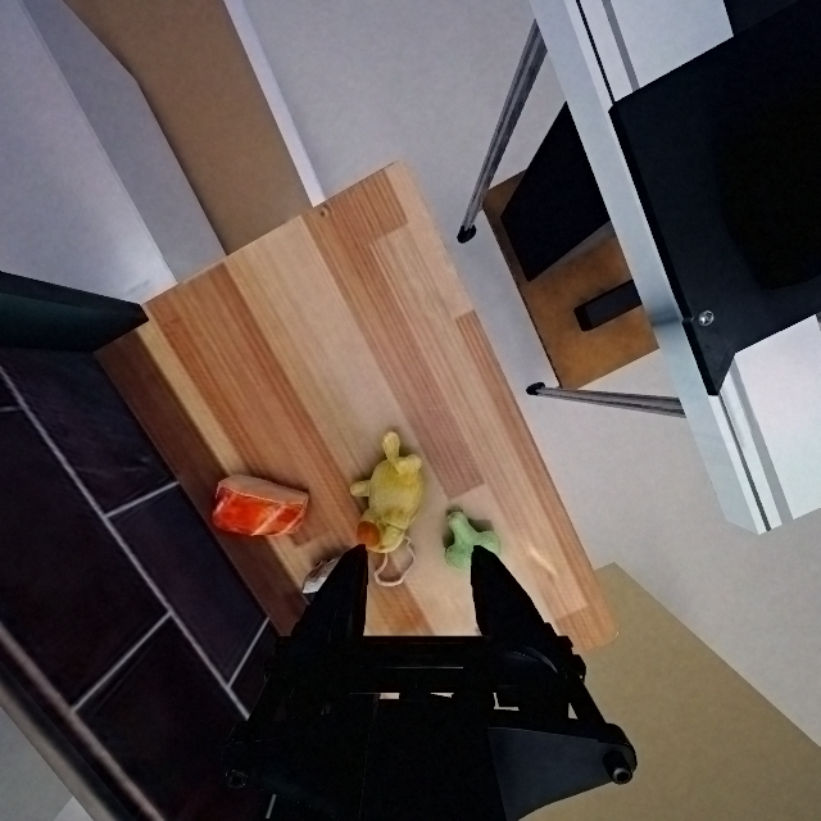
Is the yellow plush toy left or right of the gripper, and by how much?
1.0 centimeters to the left

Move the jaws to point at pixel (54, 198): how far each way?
25.0 centimeters to the left and 21.5 centimeters up

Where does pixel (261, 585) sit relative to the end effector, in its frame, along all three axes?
12.1 centimeters to the left, 6.8 centimeters down and 6.7 centimeters forward

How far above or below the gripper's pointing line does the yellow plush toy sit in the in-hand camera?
2.0 centimeters up

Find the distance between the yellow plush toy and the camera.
15.8 centimeters

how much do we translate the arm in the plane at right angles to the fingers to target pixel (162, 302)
17.0 centimeters to the left and 14.2 centimeters up

